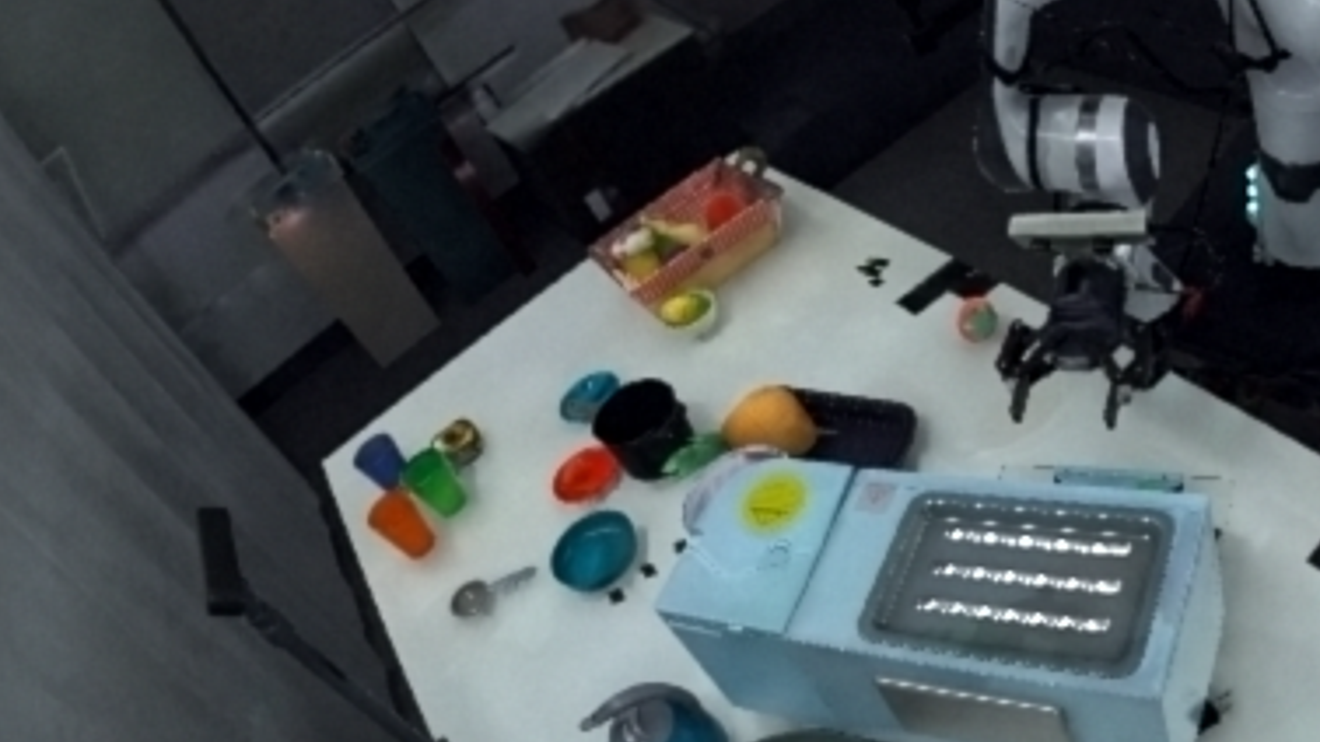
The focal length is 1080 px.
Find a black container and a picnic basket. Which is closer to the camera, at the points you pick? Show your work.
Black container: at (642, 418), depth ≈ 142.8 cm
Picnic basket: at (691, 204), depth ≈ 171.0 cm
Comparison: 142.8 < 171.0
Closer to the camera: black container
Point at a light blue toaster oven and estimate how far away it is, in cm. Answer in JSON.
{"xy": [754, 565], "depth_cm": 92.4}
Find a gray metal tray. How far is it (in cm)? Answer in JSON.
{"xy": [1101, 572], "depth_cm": 78.8}
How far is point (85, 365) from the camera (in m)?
1.79
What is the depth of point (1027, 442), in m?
1.17
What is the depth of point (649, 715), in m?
1.01
